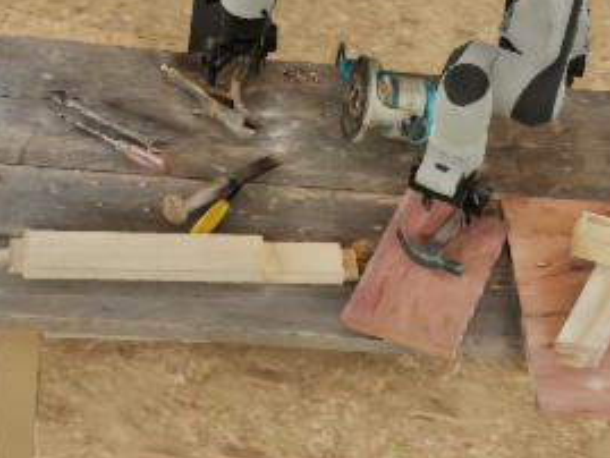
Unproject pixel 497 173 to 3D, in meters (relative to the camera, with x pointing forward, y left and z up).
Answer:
(3.286, -0.346, 0.100)

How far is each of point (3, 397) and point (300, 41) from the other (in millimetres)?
2071

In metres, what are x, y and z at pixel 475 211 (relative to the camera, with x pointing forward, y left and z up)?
(2.948, -0.274, 0.028)

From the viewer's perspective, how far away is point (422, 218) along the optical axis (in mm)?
3111

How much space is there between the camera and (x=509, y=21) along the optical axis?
141.71 inches

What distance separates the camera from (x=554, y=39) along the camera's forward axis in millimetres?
2824

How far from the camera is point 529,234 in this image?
3142 millimetres

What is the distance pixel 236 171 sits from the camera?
315.6cm

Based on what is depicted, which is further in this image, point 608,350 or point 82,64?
point 82,64

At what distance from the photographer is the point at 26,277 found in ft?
9.488

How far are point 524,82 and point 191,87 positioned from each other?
2.468ft

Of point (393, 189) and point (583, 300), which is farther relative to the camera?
point (393, 189)

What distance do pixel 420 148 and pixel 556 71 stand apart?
557mm

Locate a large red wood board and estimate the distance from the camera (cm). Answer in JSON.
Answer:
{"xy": [572, 397], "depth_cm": 286.1}

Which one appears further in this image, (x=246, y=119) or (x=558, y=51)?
(x=246, y=119)

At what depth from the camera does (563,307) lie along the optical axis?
301.6 cm

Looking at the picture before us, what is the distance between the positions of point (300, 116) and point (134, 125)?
0.302 metres

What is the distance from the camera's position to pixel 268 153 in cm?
323.7
